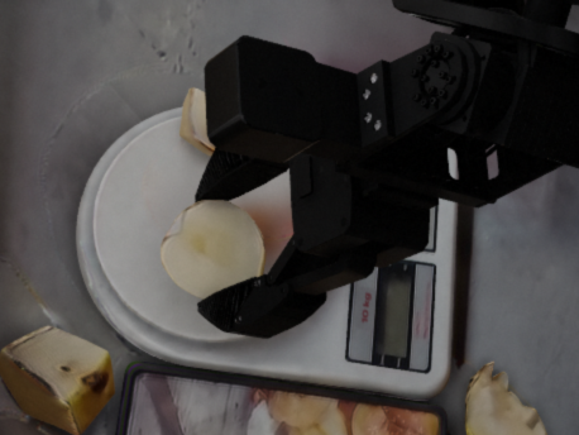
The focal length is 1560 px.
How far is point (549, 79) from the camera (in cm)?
70.7
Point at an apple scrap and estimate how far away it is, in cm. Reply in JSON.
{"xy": [499, 422], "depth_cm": 99.0}
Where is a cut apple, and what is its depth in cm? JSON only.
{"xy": [204, 261], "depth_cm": 91.2}
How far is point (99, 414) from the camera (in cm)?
96.6
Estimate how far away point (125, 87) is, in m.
1.04
